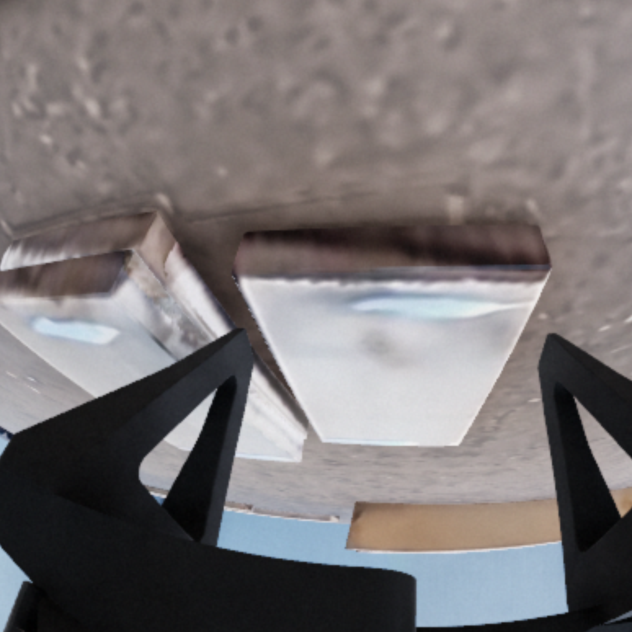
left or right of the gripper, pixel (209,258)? left
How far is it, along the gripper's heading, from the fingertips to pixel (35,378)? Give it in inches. around 2.3 inches
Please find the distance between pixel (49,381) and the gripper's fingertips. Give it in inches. around 11.9 inches
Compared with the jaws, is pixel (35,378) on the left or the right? left
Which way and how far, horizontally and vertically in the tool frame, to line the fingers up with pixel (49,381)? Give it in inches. left 10.7 inches; down 4.8 inches
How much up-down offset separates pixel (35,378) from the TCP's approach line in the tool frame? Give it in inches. down 4.8 inches
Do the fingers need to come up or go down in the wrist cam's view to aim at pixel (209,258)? up
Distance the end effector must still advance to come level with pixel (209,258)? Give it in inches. around 0.4 inches
